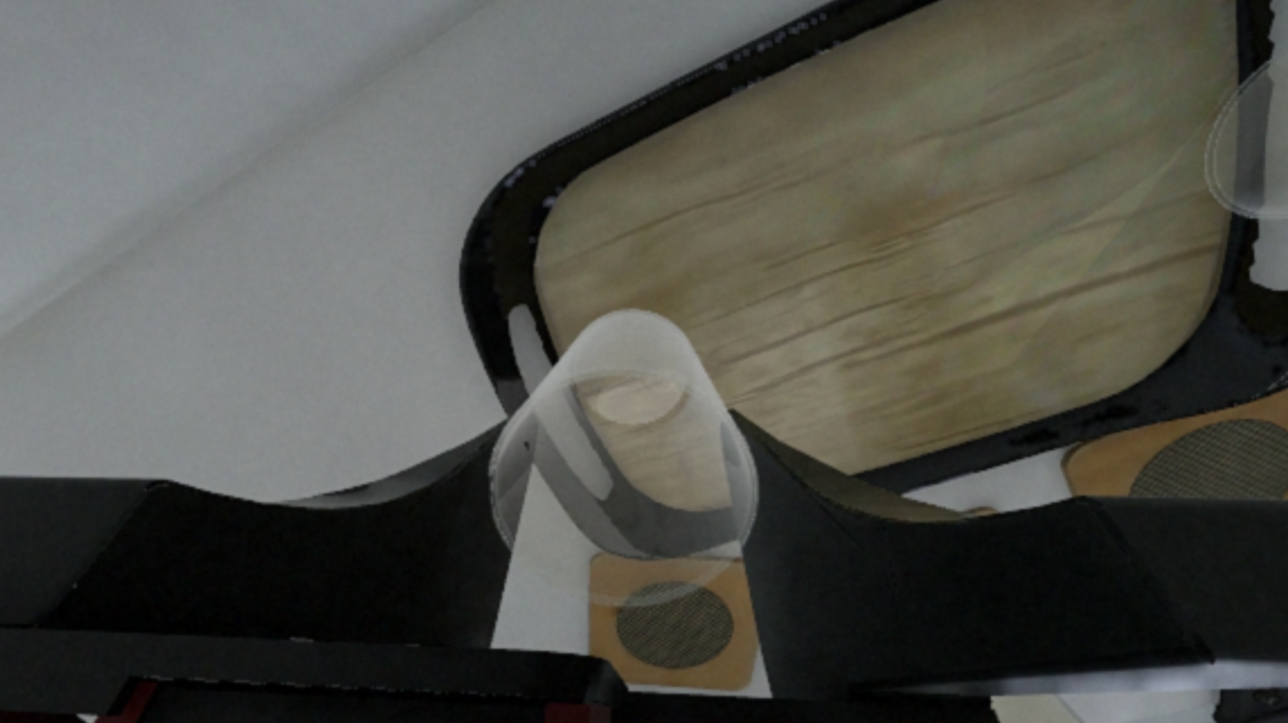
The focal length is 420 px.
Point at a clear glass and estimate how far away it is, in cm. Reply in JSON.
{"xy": [640, 404], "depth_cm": 22.1}
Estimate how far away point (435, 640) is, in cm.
8.5
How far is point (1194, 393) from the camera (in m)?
0.254
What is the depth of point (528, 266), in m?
0.263
